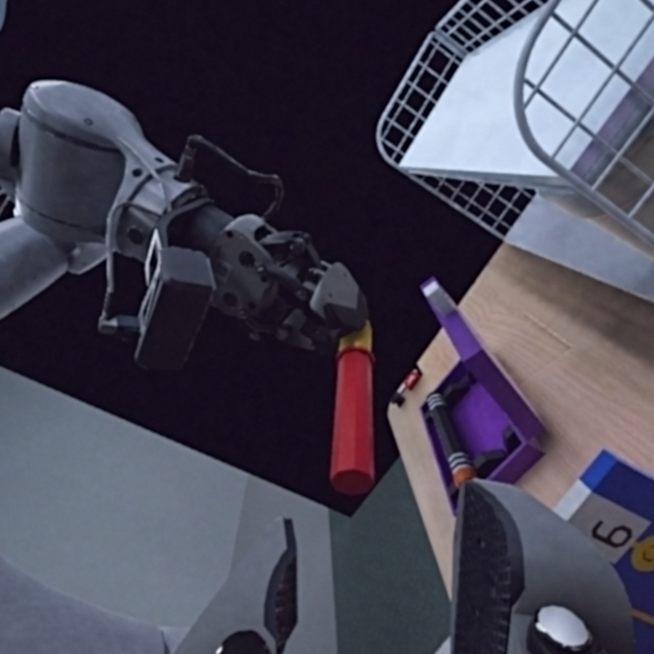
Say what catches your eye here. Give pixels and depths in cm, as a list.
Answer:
- black cylindrical baton [436, 400]: 52.6 cm
- purple case [480, 395]: 49.7 cm
- red cylindrical stick [359, 410]: 25.3 cm

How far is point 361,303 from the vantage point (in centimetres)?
32.8

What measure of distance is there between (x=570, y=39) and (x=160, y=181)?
0.250 metres

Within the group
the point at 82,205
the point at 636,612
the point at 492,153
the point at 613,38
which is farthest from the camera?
the point at 82,205

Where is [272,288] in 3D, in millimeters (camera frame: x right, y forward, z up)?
(-44, 335, 31)

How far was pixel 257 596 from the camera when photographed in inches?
3.46

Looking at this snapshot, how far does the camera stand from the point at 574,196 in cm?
26.2

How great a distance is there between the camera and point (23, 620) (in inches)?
9.60

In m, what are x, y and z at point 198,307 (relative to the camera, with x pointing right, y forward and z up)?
(-0.067, 0.219, 0.010)

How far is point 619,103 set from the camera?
186 mm

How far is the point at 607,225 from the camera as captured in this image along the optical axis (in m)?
0.283

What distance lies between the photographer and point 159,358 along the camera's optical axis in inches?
9.34

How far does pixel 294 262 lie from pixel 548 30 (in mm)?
259

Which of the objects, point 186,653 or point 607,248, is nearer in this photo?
point 186,653

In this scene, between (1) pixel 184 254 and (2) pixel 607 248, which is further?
(2) pixel 607 248

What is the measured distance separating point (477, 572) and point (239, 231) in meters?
0.254

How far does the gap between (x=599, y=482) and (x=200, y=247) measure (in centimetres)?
26.8

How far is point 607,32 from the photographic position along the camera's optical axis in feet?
0.737
